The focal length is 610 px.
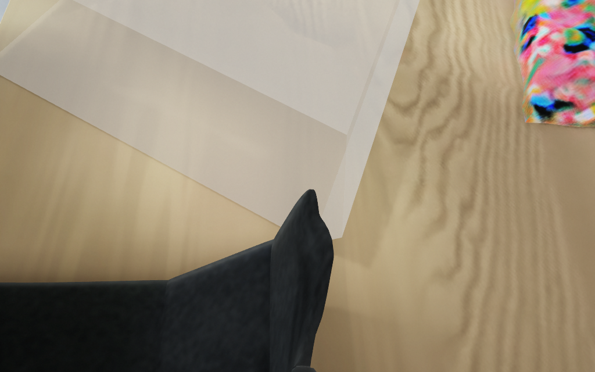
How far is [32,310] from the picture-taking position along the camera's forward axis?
11.54 inches

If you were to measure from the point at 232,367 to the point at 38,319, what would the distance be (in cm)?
10.1

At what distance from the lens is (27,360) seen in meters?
0.279

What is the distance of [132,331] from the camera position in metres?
0.292

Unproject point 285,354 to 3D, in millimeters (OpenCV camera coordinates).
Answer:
(-5, 64, 232)

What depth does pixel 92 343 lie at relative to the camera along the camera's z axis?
0.287 metres

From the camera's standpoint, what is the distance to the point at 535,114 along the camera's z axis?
0.411 metres

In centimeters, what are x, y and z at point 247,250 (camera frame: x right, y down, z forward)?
(-2.4, 3.1, 29.2)

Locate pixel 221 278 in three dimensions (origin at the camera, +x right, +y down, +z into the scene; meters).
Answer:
(-0.036, 0.044, 0.290)

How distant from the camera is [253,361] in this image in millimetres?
256

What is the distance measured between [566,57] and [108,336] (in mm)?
339

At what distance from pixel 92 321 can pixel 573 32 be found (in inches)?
14.26

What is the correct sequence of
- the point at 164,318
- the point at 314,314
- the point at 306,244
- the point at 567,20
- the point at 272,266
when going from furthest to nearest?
the point at 567,20, the point at 164,318, the point at 272,266, the point at 306,244, the point at 314,314

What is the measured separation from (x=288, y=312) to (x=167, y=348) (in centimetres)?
7.8

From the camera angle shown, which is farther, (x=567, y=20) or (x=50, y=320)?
(x=567, y=20)

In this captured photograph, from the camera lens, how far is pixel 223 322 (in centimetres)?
27.5

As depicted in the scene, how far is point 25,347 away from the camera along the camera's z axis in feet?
0.926

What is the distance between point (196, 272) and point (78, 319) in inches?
2.34

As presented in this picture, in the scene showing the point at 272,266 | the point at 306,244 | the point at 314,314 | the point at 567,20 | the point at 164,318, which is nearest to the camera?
the point at 314,314

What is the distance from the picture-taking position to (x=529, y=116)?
41.3 cm

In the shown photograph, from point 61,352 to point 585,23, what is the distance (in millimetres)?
396

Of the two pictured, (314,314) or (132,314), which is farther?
(132,314)
